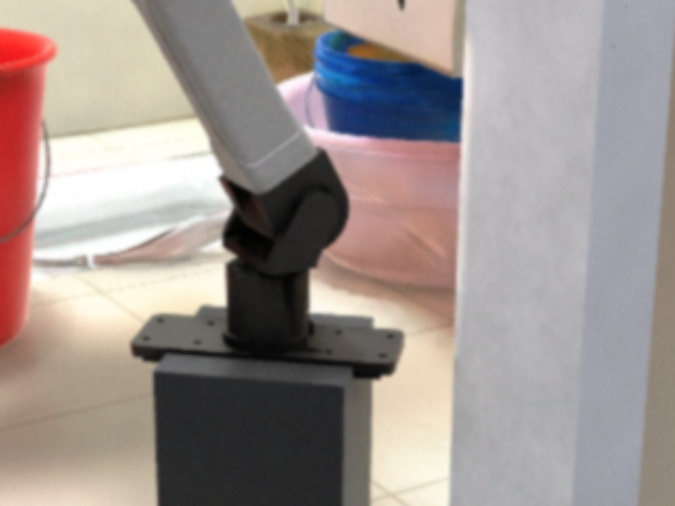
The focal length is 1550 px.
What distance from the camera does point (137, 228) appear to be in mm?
2311

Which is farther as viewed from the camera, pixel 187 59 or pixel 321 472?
pixel 321 472

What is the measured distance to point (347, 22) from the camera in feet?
5.61

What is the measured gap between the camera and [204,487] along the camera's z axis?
3.730 ft

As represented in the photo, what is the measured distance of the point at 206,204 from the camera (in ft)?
7.63

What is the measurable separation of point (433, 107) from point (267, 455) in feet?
2.52

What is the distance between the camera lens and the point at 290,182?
1100 millimetres

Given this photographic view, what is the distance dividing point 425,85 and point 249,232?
66.4cm

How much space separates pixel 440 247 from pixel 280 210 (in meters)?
0.72

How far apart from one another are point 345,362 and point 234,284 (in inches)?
3.89

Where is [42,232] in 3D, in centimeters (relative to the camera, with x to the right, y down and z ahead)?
(-42.5, -3.0, 220.9)

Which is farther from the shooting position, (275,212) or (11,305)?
(11,305)

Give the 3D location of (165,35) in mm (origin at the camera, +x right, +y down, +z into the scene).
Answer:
(-116, -147, 1043)

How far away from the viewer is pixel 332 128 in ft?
6.20

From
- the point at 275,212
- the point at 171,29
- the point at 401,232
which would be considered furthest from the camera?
the point at 401,232

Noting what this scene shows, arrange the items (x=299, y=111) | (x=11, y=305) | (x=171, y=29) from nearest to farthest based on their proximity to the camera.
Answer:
(x=171, y=29) < (x=11, y=305) < (x=299, y=111)

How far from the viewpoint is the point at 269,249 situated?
1.15 meters

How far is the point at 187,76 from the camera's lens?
3.482ft

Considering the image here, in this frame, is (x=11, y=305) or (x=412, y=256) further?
(x=412, y=256)

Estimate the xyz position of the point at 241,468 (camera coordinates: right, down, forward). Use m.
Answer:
(-0.070, 0.157, 1.126)

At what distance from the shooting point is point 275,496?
1.13m

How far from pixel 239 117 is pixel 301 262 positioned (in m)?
0.12

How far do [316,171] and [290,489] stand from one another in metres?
0.23
